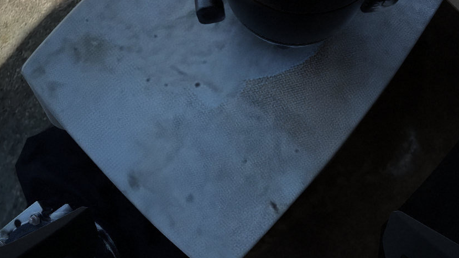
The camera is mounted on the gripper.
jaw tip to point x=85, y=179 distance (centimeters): 43.1
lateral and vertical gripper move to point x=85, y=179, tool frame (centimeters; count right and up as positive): [-23.6, -21.5]
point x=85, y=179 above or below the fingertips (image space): above
